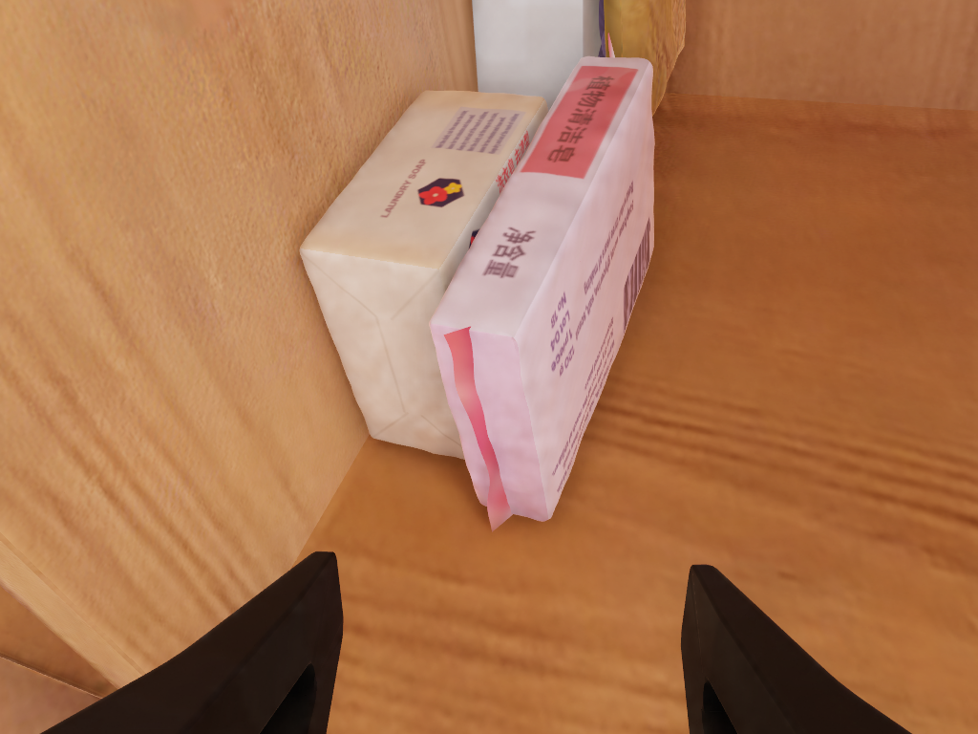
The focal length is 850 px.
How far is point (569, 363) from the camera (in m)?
0.200
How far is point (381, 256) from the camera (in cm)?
18.5
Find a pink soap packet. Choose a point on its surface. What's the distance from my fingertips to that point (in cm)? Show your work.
Where the fingertips would meet: pixel (511, 593), depth ≈ 11.6 cm
Pink soap packet: pixel (543, 343), depth ≈ 18.1 cm
Forward = object depth - fingertip depth = 18.1 - 11.6 = 6.5 cm
Right of the fingertips ≈ 0.9 cm
Down from the fingertips ≈ -3.6 cm
Distance = √(forward² + right² + down²) = √(6.5² + 0.9² + (-3.6)²) = 7.5 cm
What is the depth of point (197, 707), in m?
0.072
